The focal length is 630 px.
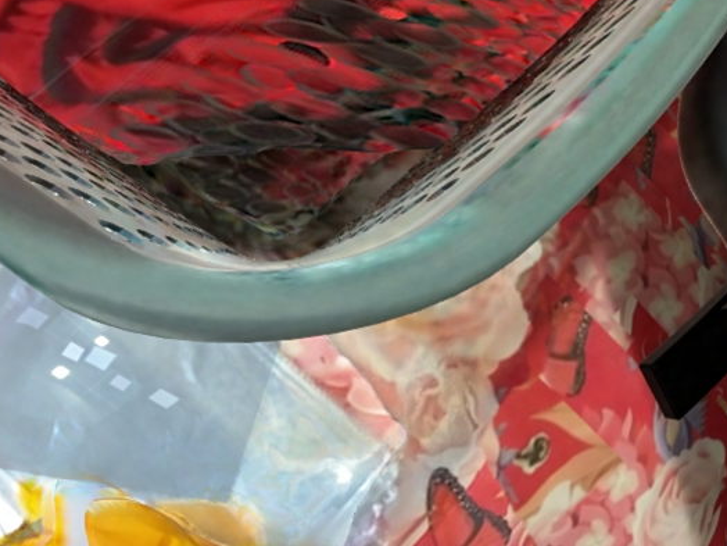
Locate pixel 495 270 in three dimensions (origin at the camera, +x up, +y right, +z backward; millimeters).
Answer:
(1, 25, -116)

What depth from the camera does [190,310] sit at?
0.11 metres

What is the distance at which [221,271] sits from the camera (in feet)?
0.37

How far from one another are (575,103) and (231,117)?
0.19 meters

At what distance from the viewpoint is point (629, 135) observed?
0.13m

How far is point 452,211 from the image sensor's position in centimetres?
12.0

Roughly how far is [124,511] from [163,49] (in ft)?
0.87

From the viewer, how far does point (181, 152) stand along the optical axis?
280 mm

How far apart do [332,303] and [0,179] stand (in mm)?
73

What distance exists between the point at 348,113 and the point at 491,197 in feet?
0.53

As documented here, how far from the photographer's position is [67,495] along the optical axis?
0.37 meters

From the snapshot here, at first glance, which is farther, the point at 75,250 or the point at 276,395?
the point at 276,395

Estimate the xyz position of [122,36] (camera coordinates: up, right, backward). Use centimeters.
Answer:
(12.8, -12.0, -29.8)

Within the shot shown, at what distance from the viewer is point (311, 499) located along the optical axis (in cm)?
39.5

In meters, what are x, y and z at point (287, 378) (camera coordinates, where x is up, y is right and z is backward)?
(-0.069, -0.050, -0.406)

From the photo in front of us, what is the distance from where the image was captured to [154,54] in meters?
0.29

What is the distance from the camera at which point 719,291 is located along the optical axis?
1.513 ft

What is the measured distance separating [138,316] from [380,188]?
1.076ft

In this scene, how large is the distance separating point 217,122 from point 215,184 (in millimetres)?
93
